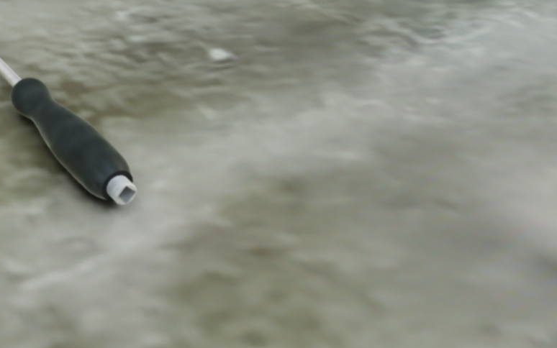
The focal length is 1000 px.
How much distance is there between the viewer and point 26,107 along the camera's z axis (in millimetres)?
465

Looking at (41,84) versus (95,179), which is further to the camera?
(41,84)

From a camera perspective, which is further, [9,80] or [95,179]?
[9,80]

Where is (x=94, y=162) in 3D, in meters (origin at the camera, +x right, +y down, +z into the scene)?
(-0.078, -0.005, 0.421)

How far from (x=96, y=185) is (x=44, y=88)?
0.077 meters

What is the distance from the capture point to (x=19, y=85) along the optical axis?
1.541 ft

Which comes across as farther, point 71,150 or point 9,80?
point 9,80

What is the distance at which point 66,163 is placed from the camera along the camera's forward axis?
43.4cm

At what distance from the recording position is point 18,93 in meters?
0.468

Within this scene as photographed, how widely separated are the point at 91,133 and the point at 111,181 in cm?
2.9

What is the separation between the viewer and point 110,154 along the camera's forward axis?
1.393ft

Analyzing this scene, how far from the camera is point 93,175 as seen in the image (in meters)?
0.420

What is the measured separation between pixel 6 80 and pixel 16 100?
0.082ft

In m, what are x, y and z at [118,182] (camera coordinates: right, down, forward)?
(-0.067, 0.004, 0.417)

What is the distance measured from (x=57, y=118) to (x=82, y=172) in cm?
3.7

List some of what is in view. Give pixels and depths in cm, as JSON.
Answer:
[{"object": "black handled screwdriver", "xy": [89, 160], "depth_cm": 42.3}]

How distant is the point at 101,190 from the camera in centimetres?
42.0

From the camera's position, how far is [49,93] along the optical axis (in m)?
0.472
